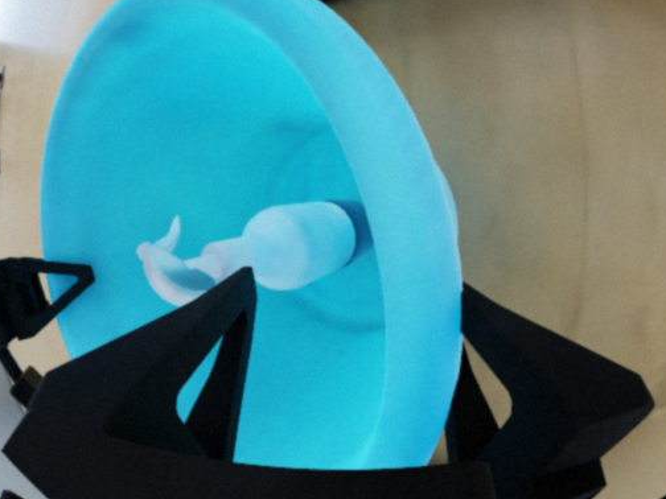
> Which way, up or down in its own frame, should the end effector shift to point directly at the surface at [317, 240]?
In the tool frame, pointing straight at the surface at [317, 240] requires the gripper to move down.
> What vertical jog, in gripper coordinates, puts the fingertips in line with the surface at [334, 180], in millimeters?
The up/down offset of the surface at [334, 180] from the tool axis, in the gripper frame, is 85 mm down.
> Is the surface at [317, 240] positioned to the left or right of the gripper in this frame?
Easy: left.
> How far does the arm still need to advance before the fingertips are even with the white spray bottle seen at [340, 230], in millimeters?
166 mm or so.
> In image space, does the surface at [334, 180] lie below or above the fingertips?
In the photo, the surface at [334, 180] is above the fingertips.
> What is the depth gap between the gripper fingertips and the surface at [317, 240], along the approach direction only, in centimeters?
Close to 13.4 cm.
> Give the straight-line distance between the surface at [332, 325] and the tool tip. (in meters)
I estimate 0.308 m.
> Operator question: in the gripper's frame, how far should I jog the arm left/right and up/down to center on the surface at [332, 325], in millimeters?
To line the gripper up with the surface at [332, 325] in its own frame, it should move 4 mm left and 236 mm down.
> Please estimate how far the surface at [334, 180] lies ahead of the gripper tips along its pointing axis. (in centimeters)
The surface at [334, 180] is 27.4 cm ahead.
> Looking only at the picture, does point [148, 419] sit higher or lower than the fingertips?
In the picture, point [148, 419] appears lower than the fingertips.
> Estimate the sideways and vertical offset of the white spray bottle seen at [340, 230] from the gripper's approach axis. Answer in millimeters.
Move the gripper 1 mm right and 84 mm down.
